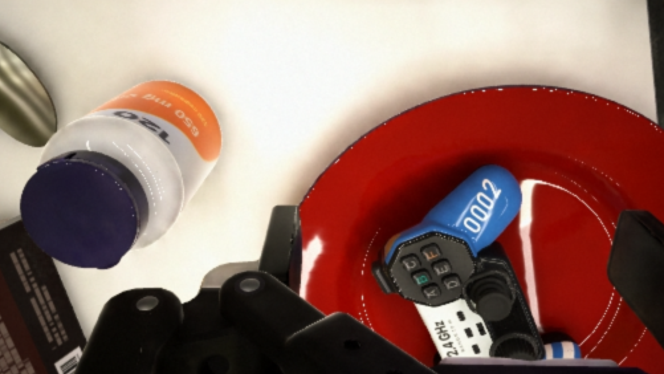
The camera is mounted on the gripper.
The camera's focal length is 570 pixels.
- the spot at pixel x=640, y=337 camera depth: 34.5 cm
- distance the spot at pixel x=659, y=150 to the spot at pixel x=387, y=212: 14.7 cm
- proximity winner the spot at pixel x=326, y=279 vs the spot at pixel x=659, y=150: the spot at pixel x=659, y=150
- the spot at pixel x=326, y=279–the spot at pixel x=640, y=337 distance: 19.5 cm
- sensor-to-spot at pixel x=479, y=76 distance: 30.4 cm
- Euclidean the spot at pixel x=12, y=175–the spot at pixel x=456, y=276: 26.7 cm
